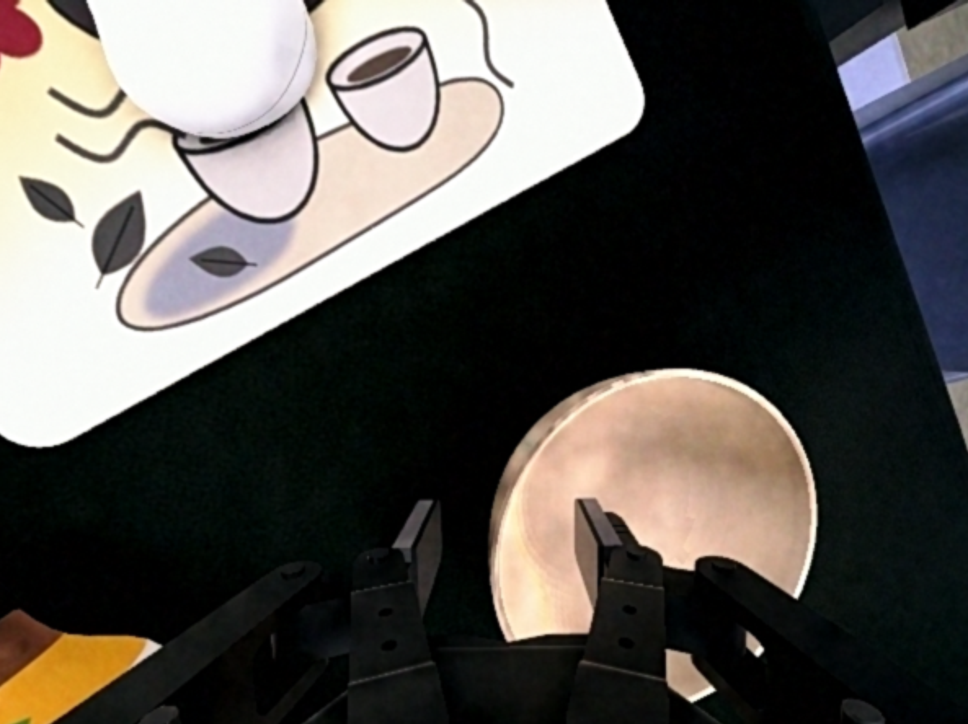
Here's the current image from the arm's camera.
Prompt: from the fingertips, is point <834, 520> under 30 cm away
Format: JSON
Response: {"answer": true}

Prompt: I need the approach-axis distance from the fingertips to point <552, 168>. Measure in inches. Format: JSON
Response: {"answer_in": 1.7}

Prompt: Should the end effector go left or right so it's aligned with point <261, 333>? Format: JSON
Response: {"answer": "left"}

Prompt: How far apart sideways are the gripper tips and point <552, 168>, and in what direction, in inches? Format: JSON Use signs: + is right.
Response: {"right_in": 0.7}

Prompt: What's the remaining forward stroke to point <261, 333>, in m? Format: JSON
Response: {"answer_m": 0.017}

